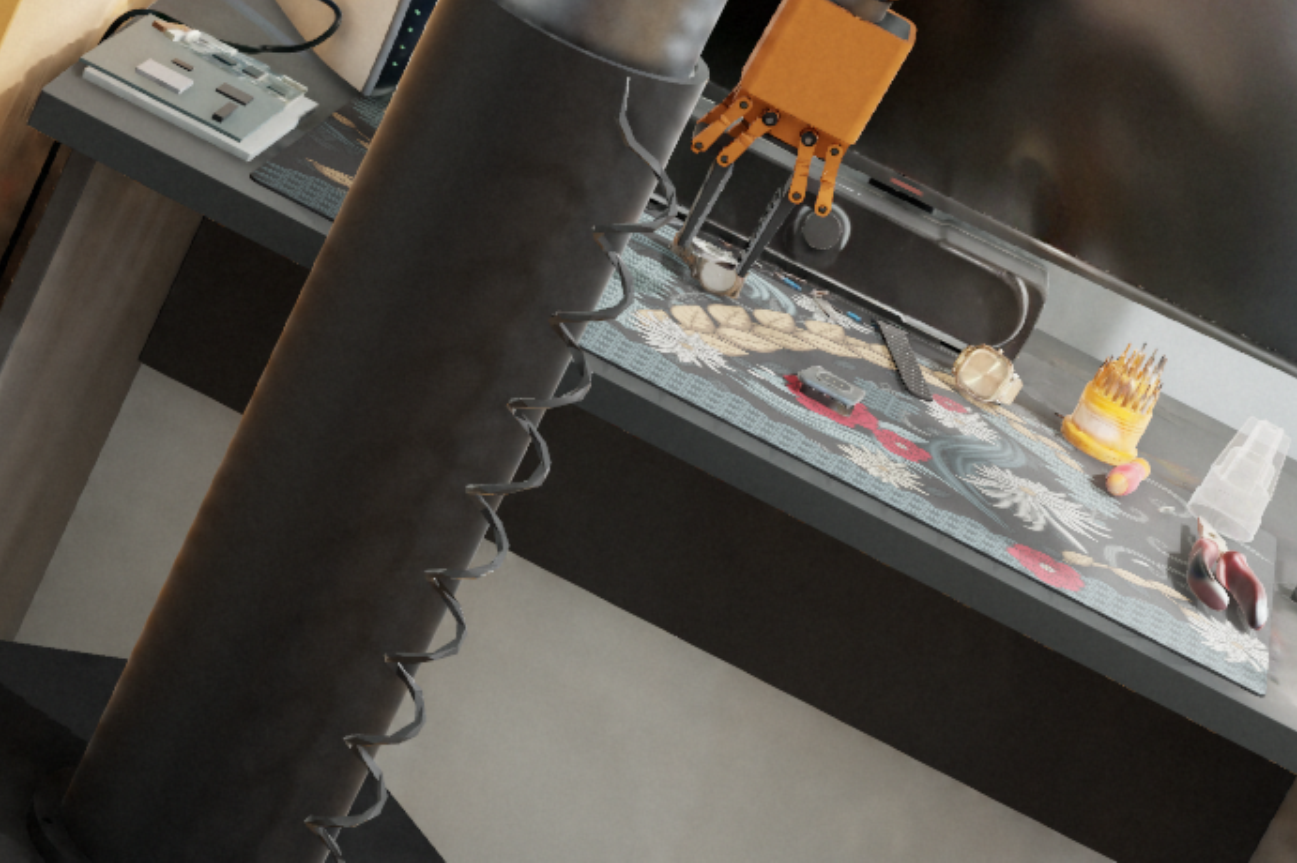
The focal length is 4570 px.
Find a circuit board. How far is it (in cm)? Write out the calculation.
Location: (181, 79)
Edge pixels: (116, 34), (275, 115)
Size in the image = sqrt((275 - 116)^2 + (115 - 34)^2) = 178 px
Actual size: about 11.7 cm
Distance = focal length * actual size / size in the image = 4570 * 11.7 / 178 = 300.4 cm
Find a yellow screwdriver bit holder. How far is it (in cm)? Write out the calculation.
Location: (1113, 402)
Edge pixels: (1088, 454), (1156, 353)
Size in the image = sqrt((1156 - 1088)^2 + (454 - 353)^2) = 122 px
Actual size: about 8.6 cm
Distance = focal length * actual size / size in the image = 4570 * 8.6 / 122 = 322.1 cm
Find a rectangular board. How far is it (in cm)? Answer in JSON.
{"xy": [259, 136], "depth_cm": 292.8}
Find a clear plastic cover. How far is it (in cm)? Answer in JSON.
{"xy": [1219, 501], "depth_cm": 311.0}
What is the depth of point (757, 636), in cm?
343.4
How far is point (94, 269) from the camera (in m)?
3.08
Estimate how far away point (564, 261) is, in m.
2.55
